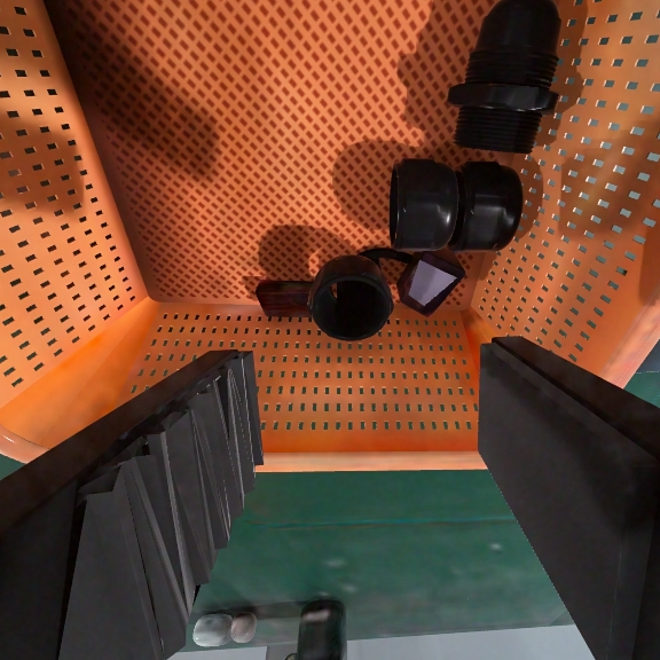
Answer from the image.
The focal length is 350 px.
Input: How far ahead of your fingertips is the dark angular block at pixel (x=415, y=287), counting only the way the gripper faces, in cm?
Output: roughly 10.9cm
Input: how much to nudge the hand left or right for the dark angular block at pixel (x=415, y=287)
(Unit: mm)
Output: right: 26mm
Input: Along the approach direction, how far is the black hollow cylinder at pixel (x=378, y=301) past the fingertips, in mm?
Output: roughly 109mm
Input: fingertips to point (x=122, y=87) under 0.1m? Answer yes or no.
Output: no
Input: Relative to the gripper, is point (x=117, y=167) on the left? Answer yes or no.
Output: yes
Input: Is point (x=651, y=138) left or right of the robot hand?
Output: right
